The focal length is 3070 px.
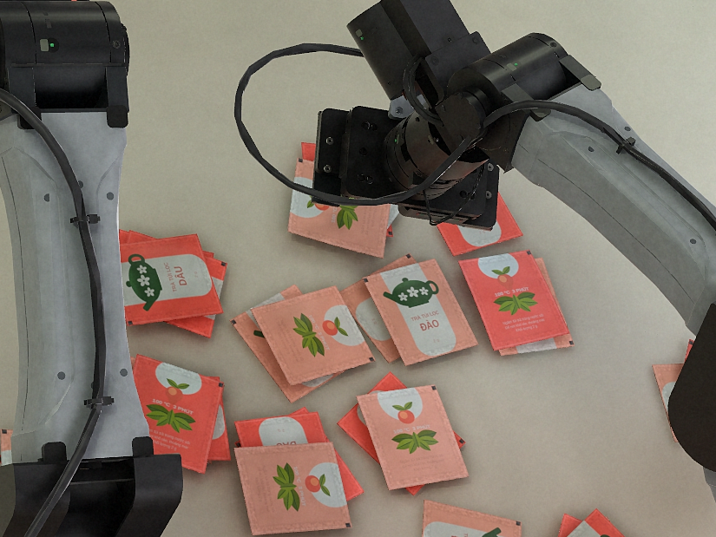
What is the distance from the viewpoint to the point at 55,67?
5.174 ft

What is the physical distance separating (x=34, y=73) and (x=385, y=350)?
2.293ft

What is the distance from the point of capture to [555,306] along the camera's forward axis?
7.526ft

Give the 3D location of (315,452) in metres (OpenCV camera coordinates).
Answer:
(-0.030, 0.129, 2.149)

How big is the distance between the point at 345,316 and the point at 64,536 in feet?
2.117

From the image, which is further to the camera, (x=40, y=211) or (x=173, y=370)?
(x=173, y=370)

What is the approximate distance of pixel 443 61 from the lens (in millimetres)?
2019

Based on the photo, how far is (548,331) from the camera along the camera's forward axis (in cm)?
228.1

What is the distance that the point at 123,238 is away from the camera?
219.6 cm

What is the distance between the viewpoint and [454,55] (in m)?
2.024

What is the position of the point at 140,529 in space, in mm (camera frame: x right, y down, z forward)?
(-113, 135, 1591)

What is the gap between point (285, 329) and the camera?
2.197m

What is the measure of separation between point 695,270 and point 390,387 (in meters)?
0.375

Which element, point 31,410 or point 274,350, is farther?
point 274,350

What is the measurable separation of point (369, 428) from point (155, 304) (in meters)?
0.176

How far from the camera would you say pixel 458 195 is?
2.138 metres

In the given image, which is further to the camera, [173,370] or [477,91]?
[173,370]
